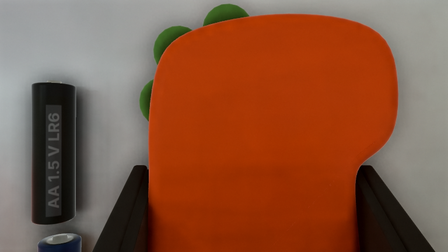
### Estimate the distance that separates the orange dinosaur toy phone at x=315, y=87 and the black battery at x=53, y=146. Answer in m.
0.087 metres.

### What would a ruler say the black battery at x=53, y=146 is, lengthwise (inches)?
1.9 inches.

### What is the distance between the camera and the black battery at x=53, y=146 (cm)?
10.5 centimetres.

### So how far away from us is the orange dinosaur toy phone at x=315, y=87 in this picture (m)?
0.082 metres.

